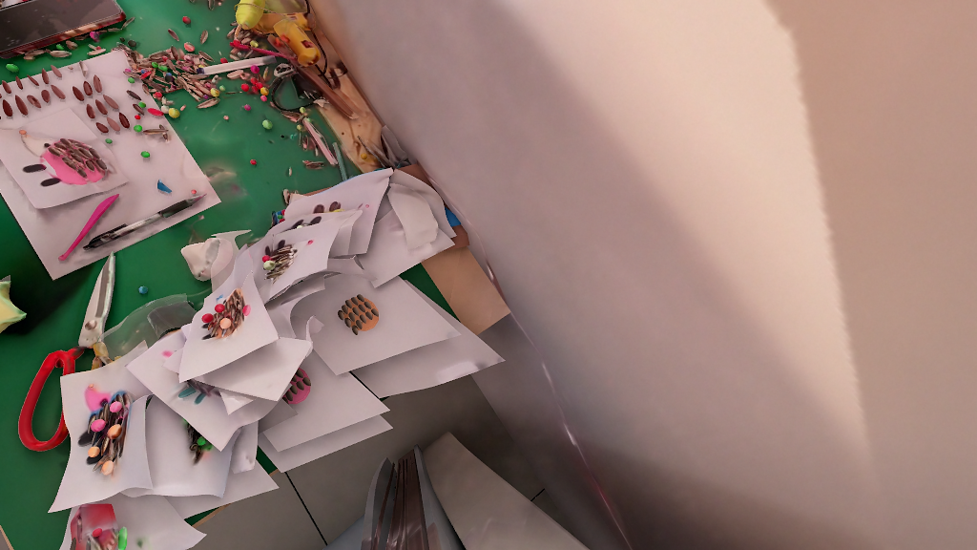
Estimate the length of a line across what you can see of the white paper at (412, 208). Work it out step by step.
Actual span ≈ 9.7 cm
Endpoints: (404, 186), (425, 244)
Apparent span = sqrt((425 - 404)^2 + (244 - 186)^2) = 62 px
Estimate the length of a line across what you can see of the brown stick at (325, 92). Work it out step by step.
Actual span ≈ 13.6 cm
Endpoints: (293, 60), (352, 119)
Apparent span = sqrt((352 - 293)^2 + (119 - 60)^2) = 83 px
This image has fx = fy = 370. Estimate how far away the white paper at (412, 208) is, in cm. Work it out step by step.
Distance from the camera = focal length * actual span / apparent span = 370 * 9.7 / 62 = 57.9 cm
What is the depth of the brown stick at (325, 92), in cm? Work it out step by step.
Distance from the camera = focal length * actual span / apparent span = 370 * 13.6 / 83 = 60.6 cm
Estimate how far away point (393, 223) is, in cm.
54.8
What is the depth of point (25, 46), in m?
0.523
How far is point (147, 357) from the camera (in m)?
0.415
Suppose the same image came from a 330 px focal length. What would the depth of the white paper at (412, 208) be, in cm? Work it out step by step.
Distance from the camera = focal length * actual span / apparent span = 330 * 9.7 / 62 = 51.6 cm
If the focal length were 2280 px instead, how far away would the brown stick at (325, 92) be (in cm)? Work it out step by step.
Distance from the camera = focal length * actual span / apparent span = 2280 * 13.6 / 83 = 373.6 cm
